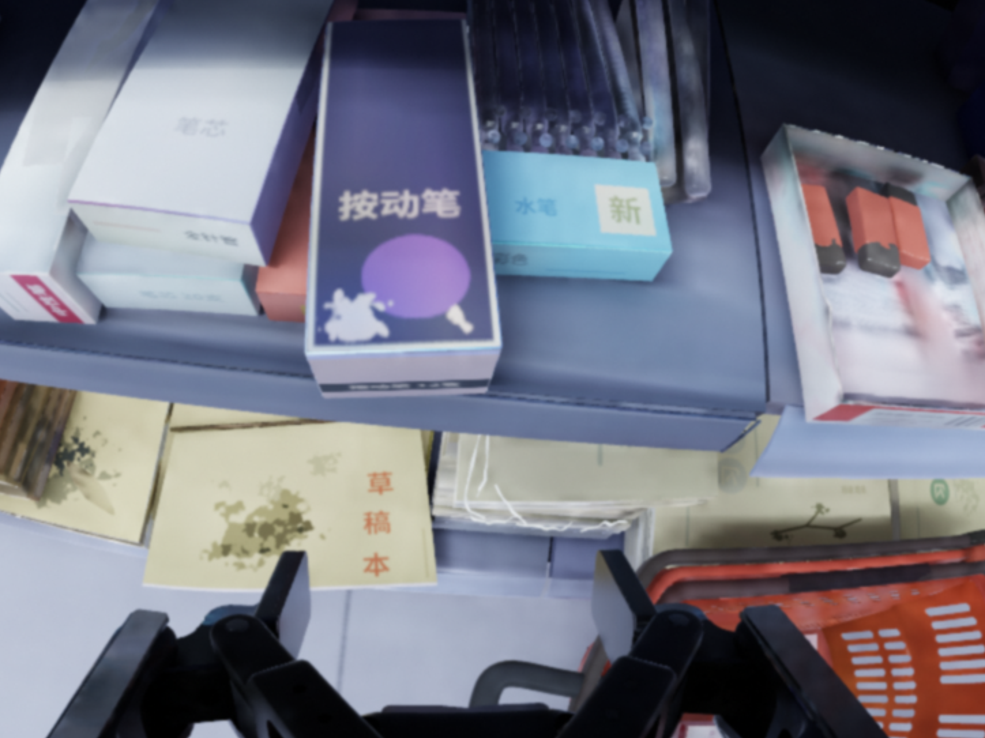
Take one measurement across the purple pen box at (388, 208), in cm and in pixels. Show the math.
Physical span: about 5.2 cm
Edge pixels: (310, 208), (488, 208)
Apparent span = 488 - 310 = 178 px
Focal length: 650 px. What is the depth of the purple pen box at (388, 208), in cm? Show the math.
Depth = focal length * physical span / apparent span = 650 * 5.2 / 178 = 19.0 cm
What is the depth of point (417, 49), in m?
0.211
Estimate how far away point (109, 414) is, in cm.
60.8
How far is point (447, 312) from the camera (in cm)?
17.4
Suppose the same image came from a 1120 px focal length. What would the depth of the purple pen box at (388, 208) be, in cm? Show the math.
Depth = focal length * physical span / apparent span = 1120 * 5.2 / 178 = 32.7 cm
